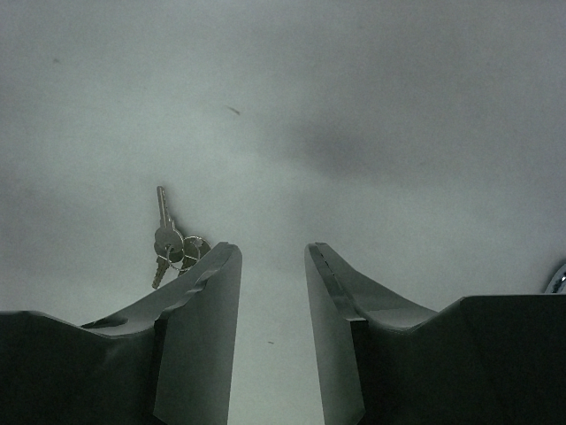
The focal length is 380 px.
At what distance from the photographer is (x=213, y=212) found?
232mm

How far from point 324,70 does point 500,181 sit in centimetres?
12.2

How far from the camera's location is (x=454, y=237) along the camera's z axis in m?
0.239

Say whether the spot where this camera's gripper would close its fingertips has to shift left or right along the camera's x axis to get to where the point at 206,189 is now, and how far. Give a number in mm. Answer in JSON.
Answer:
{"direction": "left", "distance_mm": 41}

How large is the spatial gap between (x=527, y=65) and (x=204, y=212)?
190mm

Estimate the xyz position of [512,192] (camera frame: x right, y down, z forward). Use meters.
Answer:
(0.135, -0.012, 0.225)

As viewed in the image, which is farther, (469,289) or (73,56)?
(469,289)

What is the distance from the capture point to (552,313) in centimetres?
3.5

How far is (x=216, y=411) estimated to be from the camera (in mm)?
104

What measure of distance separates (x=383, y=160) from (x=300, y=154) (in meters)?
0.047

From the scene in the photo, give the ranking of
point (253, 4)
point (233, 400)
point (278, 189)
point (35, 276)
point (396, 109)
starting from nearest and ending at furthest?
1. point (253, 4)
2. point (396, 109)
3. point (278, 189)
4. point (35, 276)
5. point (233, 400)

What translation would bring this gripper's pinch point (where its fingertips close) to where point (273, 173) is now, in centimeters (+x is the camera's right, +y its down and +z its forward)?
(-0.1, -3.2, 7.6)

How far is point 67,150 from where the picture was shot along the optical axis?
21.5cm

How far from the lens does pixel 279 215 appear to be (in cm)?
23.3

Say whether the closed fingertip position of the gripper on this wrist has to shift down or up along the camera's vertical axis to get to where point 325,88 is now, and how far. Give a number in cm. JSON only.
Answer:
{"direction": "up", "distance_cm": 7.4}

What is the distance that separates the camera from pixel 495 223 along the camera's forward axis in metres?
0.234

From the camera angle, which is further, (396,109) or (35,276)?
(35,276)

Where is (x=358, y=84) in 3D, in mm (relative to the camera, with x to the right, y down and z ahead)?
(39, -66, 197)

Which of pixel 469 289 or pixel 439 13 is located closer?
pixel 439 13

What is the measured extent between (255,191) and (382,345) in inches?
6.63

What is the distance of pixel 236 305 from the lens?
0.452 feet

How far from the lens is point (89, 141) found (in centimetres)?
21.2

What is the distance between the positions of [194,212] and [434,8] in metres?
0.167

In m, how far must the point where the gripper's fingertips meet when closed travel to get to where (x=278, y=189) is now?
0.083

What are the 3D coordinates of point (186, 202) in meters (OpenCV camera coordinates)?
(-0.058, -0.006, 0.229)

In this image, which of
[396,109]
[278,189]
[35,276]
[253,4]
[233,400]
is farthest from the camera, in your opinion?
[233,400]

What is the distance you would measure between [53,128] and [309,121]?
140 mm
